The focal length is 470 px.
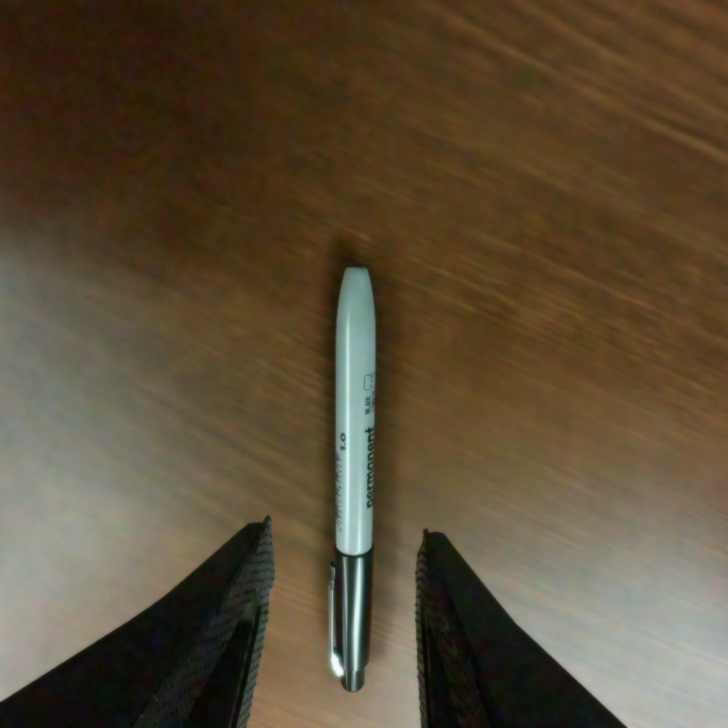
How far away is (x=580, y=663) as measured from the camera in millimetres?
166

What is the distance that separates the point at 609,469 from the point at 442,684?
0.327 ft

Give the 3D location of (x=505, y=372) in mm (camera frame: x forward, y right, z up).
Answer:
(145, 44, -2)

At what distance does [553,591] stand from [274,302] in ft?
0.440

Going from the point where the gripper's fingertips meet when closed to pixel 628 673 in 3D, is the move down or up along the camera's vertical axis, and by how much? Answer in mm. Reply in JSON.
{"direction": "down", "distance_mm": 71}

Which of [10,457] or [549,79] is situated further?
[10,457]

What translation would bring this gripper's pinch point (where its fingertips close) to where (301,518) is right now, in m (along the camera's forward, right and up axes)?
(0.059, -0.017, -0.013)

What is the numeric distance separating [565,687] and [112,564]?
16.2 cm

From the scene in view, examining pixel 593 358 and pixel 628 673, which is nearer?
pixel 593 358

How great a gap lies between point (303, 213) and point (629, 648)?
183 mm

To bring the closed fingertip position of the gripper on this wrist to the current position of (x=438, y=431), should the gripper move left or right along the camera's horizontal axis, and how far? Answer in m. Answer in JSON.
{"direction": "right", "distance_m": 0.027}

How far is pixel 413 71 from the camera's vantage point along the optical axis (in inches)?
5.05

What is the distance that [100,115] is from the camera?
0.133 metres

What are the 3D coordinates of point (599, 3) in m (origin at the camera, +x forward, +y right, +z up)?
(0.124, 0.062, 0.095)

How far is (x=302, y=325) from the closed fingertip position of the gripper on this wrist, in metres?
0.070

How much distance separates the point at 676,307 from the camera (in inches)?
5.48

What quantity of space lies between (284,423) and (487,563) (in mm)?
83

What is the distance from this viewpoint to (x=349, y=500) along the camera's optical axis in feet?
0.465

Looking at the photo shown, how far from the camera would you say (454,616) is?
6.2 centimetres

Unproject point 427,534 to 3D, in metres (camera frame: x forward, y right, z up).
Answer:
(0.086, 0.012, -0.031)

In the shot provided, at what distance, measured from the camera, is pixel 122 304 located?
5.67 inches

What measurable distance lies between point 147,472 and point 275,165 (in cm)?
10.6

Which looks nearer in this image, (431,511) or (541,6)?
(541,6)

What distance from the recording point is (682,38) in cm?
12.5

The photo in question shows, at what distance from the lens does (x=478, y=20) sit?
0.411ft
